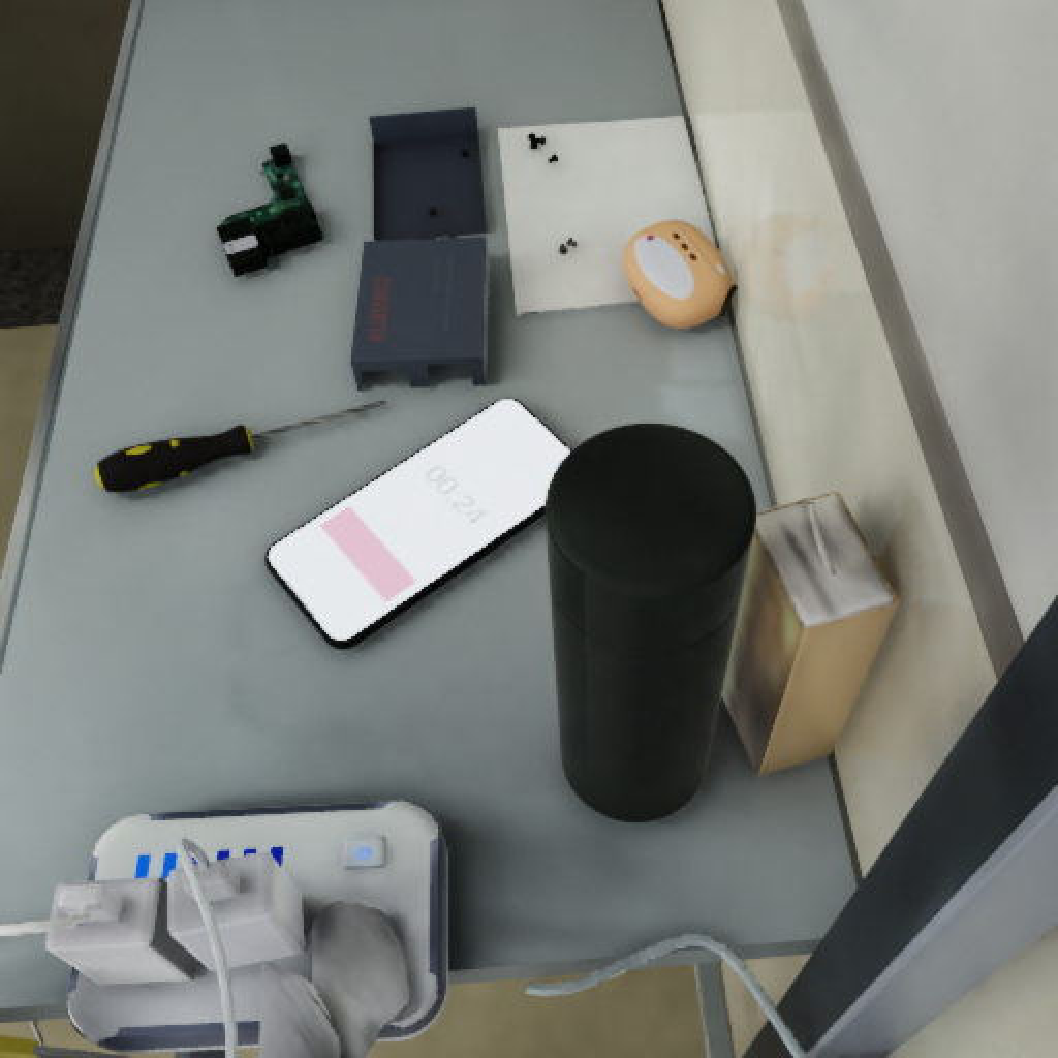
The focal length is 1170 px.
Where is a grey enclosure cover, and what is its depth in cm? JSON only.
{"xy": [437, 300], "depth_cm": 66.0}
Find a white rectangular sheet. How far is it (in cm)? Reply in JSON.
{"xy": [614, 162], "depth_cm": 75.5}
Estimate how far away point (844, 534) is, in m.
0.431
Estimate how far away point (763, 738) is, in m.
0.495
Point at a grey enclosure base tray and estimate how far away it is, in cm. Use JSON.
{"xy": [410, 162], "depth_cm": 76.6}
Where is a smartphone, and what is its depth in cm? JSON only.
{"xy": [457, 505], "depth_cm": 60.0}
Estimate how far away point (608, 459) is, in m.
0.374
